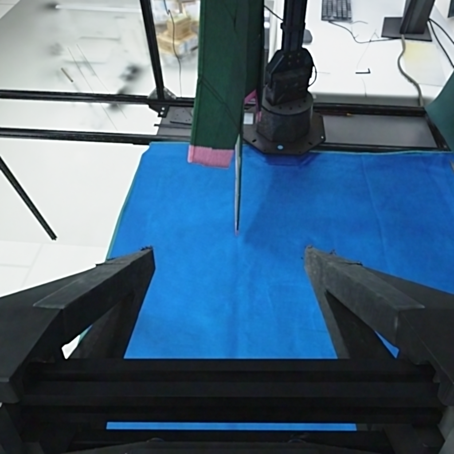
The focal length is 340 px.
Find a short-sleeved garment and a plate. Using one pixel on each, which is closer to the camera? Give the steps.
Short-sleeved garment: at (223, 110), depth ≈ 30.6 cm
Plate: at (186, 119), depth ≈ 91.0 cm
Comparison: 30.6 < 91.0
Answer: short-sleeved garment
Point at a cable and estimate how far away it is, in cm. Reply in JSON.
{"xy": [421, 100], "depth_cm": 97.7}
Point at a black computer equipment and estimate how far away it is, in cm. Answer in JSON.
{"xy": [397, 27], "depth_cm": 124.8}
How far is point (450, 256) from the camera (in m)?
0.660
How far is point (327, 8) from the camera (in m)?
1.344
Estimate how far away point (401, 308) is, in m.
0.084
